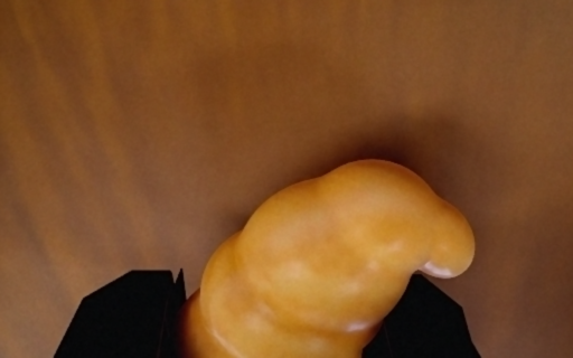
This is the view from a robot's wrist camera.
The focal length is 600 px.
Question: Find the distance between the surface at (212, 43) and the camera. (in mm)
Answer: I'd say 89 millimetres.

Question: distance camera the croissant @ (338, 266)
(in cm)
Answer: It's about 7.2 centimetres away.

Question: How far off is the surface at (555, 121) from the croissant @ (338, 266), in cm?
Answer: My estimate is 4.9 centimetres.

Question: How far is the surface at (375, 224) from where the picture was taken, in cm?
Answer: 7.2 centimetres or so.

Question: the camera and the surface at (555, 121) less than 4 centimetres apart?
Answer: No.

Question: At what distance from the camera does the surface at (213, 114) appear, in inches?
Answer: That's 3.8 inches.

